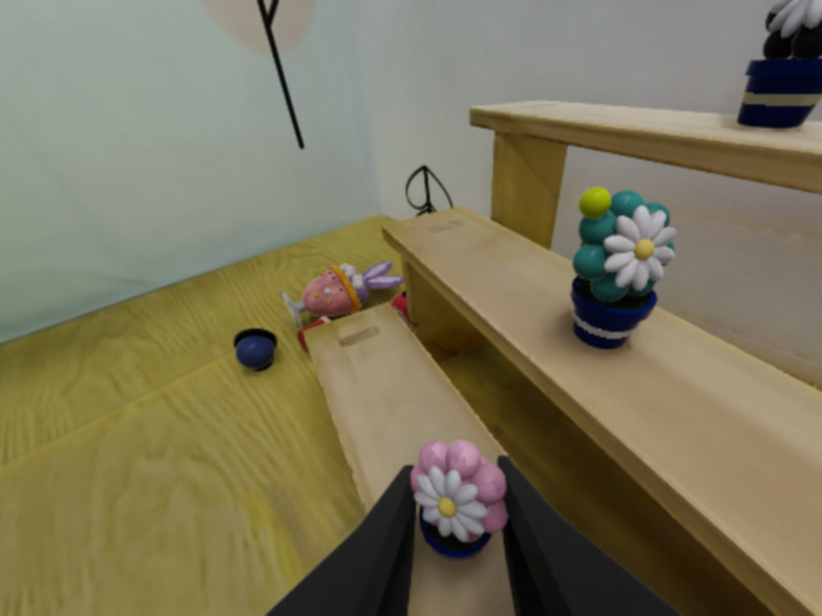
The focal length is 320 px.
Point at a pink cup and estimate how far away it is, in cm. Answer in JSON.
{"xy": [331, 288], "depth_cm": 27.9}
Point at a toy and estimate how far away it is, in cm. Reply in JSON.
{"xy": [446, 495], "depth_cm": 8.4}
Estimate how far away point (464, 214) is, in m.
0.212
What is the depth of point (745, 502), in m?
0.071
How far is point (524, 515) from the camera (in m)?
0.067
